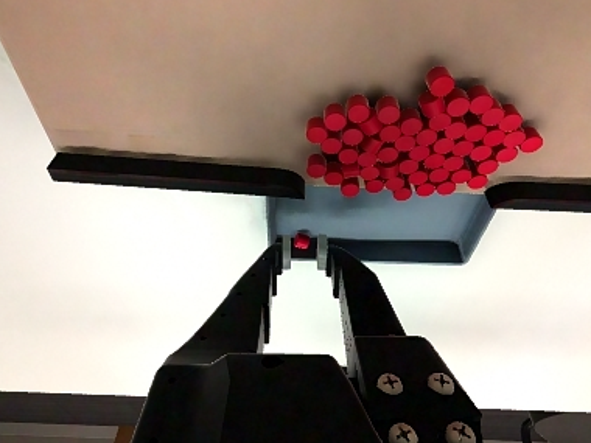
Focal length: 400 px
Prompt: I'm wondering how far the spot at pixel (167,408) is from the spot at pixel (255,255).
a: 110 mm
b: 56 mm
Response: a

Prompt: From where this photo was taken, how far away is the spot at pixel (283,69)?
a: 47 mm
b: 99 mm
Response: b

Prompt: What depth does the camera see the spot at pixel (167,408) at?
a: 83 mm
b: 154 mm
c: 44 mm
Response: a

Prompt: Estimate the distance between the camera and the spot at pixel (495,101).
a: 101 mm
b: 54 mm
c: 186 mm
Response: a

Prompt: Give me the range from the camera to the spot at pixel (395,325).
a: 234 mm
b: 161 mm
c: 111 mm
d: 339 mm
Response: c

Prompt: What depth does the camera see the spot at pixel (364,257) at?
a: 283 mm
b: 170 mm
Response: b

